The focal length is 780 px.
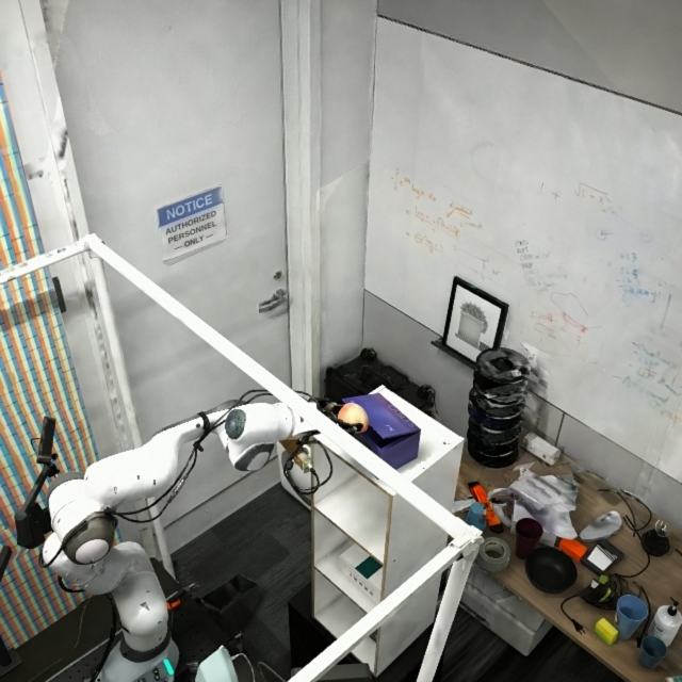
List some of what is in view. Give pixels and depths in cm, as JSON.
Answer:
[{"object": "white rectangular block", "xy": [539, 445], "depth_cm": 301.1}, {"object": "pale angular block", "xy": [218, 662], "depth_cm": 195.1}, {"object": "filament spool", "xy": [489, 448], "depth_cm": 296.6}, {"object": "framed drawing", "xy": [471, 329], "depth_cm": 311.2}, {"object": "peach", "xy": [347, 412], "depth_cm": 191.3}, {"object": "black bowl", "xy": [563, 571], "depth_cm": 261.6}]

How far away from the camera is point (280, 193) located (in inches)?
122.14

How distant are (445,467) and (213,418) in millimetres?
704

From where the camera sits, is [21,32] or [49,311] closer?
[21,32]

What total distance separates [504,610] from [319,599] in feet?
2.857

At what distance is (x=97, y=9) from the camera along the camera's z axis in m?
2.243

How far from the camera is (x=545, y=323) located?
2842mm

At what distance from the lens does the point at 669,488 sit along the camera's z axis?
2.736 meters

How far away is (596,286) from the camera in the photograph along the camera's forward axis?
8.538 ft

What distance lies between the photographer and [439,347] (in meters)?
3.250

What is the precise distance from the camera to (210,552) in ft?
11.535

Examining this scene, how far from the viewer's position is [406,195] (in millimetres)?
3102

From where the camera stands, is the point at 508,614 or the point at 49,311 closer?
the point at 49,311

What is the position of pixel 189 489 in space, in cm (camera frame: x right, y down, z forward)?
(-70.2, 68.7, 359.9)

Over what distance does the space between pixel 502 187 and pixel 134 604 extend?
70.92 inches

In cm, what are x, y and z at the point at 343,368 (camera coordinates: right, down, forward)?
(1.2, 12.7, 365.0)

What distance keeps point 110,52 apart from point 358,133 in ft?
3.464

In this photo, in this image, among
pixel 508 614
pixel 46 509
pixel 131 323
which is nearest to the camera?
pixel 46 509
